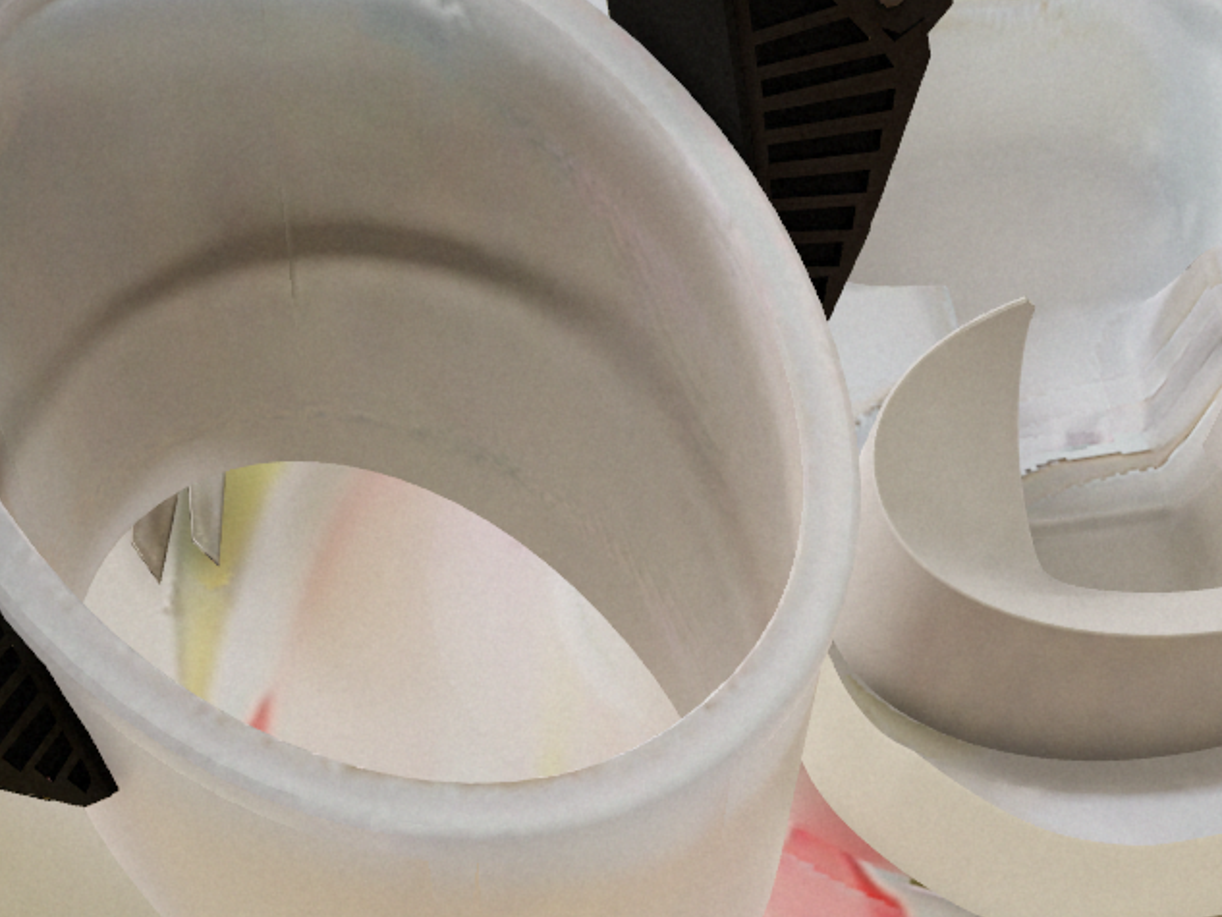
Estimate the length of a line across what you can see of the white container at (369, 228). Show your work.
Real size ≈ 8.8 cm
Edge pixels: (36, 654), (820, 301)
Apparent size = √((820 - 36)² + (654 - 301)²) = 860 px
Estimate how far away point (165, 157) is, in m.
0.31
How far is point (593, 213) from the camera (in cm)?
28.7
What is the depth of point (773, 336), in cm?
25.5
